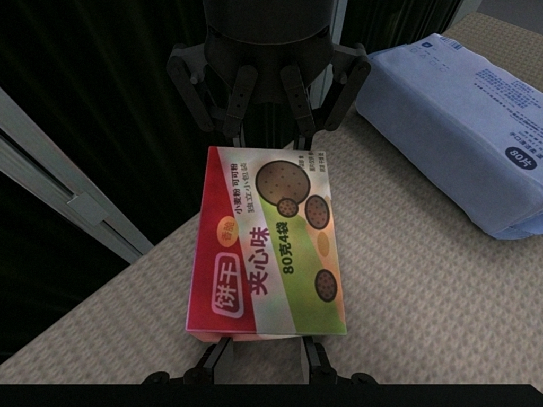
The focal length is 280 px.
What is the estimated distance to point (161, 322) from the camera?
21.8 cm

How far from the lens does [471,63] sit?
10.80 inches

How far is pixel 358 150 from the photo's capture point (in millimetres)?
308

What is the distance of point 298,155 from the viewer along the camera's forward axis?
0.24 metres

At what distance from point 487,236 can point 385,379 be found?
0.16 meters

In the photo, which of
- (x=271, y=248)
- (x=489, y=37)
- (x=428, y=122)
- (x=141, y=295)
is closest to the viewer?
(x=271, y=248)

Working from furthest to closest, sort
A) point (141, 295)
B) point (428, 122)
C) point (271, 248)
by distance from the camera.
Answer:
point (428, 122)
point (141, 295)
point (271, 248)

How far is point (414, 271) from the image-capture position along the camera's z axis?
0.782 ft

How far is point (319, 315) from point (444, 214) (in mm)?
172

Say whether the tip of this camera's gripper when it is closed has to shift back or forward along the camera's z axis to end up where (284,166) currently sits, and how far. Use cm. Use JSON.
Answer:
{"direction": "forward", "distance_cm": 4.3}

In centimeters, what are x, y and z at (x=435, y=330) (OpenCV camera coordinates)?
(12.5, 9.7, 21.5)

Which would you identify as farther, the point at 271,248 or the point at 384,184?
the point at 384,184

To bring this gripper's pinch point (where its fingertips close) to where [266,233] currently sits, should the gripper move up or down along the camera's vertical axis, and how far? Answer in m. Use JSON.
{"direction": "up", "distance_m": 0.079}

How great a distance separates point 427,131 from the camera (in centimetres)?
25.5

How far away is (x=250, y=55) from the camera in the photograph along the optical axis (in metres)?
0.18

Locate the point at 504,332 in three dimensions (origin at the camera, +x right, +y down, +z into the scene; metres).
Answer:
(0.177, 0.098, 0.214)

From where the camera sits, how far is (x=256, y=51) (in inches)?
6.93

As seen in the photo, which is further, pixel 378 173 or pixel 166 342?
pixel 378 173

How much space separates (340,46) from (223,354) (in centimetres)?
21.1

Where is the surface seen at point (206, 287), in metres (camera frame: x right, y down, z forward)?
(-0.043, 0.055, 0.184)

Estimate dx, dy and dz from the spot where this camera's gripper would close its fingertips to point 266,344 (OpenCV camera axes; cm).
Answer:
(0.0, 0.5, 1.9)

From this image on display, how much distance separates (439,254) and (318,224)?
0.12m

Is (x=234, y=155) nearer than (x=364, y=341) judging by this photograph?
No

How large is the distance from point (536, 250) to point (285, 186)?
23.0 cm

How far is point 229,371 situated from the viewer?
0.18 m

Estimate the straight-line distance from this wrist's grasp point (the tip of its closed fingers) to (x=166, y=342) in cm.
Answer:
7.8

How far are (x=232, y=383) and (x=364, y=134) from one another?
27.3 cm
